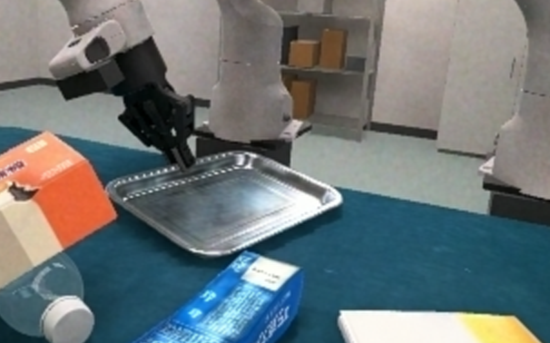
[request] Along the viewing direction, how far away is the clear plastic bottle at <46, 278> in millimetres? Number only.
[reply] 354
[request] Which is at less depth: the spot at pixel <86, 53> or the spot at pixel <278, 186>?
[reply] spot at pixel <86, 53>
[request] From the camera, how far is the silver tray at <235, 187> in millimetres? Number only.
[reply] 678
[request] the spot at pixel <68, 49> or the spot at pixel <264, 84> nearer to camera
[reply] spot at pixel <68, 49>
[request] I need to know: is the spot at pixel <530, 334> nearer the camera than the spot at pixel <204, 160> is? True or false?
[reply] True.
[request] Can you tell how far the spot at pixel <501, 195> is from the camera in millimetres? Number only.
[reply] 795
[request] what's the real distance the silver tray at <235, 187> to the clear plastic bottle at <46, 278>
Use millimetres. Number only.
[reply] 345
